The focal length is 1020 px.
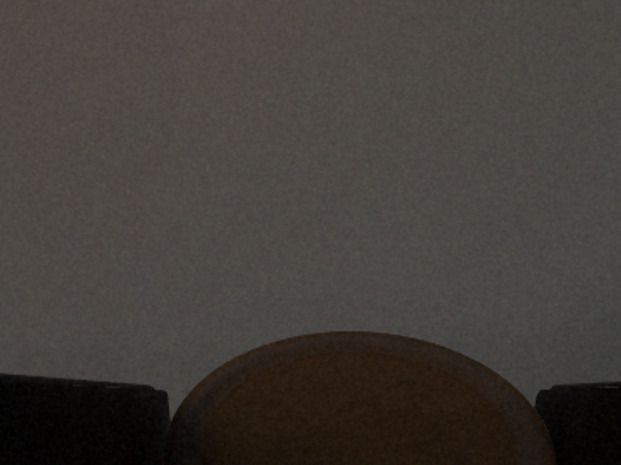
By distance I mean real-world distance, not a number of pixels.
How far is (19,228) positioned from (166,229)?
0.039 m

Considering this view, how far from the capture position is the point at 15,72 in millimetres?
250

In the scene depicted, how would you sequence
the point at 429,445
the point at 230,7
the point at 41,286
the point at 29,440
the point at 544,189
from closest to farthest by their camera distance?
the point at 29,440, the point at 429,445, the point at 230,7, the point at 41,286, the point at 544,189

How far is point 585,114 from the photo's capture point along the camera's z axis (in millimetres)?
288

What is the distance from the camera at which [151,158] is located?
0.267 m

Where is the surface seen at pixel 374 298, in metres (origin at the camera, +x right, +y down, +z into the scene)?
(0.019, 0.019, 0.300)

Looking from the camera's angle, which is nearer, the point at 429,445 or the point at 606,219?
the point at 429,445

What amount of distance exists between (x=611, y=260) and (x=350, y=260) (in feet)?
0.271

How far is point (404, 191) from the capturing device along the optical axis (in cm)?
28.7

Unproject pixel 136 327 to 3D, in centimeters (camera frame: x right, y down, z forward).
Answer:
(-4.9, 2.7, 28.7)

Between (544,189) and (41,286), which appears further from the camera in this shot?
(544,189)

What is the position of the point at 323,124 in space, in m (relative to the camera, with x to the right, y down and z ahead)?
(0.004, -0.029, 0.273)

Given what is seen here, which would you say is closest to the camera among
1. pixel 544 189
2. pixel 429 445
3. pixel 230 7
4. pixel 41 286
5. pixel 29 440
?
pixel 29 440

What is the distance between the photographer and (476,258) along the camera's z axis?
30.1 centimetres

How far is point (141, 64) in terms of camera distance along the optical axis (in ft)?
0.839

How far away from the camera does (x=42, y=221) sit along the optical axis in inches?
10.55

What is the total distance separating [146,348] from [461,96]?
4.47 inches

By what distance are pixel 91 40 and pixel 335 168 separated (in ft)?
0.242

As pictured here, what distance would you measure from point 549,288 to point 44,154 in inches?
6.08

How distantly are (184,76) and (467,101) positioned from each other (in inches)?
3.06

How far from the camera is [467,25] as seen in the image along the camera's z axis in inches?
10.61

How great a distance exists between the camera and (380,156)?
280 millimetres

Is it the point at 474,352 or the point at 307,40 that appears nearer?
the point at 307,40
